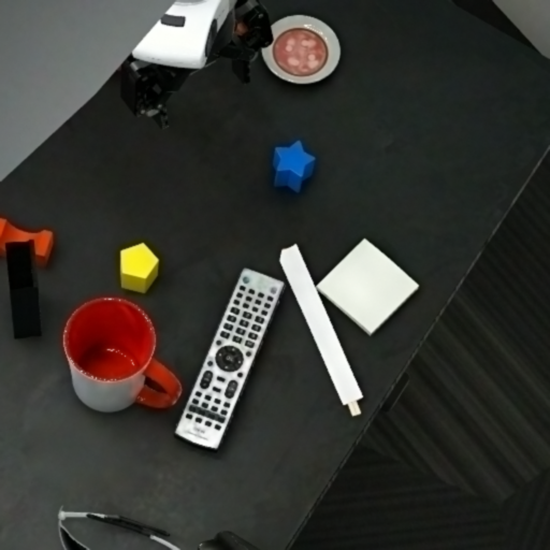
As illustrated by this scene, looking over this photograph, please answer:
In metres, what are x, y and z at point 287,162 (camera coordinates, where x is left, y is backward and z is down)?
(-0.013, -2.239, -0.120)

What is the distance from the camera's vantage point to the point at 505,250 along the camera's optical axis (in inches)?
125.58

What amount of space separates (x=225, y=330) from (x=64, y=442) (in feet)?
0.66

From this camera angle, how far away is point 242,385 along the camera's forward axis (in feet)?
7.06

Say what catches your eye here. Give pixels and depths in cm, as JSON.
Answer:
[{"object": "small dish", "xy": [312, 46], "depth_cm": 234.0}, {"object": "long white strip", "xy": [316, 323], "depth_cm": 220.3}, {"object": "glasses", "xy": [68, 540], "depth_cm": 206.0}, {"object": "yellow pentagonal block", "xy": [133, 260], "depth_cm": 217.7}, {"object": "white square slab", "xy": [378, 279], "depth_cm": 222.4}]

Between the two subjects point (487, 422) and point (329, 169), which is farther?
point (487, 422)

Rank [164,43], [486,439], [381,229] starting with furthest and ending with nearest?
[486,439] > [381,229] > [164,43]

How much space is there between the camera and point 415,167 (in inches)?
90.36

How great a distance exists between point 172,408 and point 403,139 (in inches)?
16.11

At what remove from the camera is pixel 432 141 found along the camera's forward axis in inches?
90.95

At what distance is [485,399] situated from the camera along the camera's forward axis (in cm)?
308.7

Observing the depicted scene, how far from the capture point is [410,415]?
10.070ft

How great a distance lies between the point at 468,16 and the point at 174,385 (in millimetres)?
597

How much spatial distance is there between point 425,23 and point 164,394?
554 mm

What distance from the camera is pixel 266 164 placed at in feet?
7.48

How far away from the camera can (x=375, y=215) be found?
2267 millimetres

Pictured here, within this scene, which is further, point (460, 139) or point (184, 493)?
point (460, 139)

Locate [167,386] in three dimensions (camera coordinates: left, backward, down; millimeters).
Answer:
(107, -2073, 110)
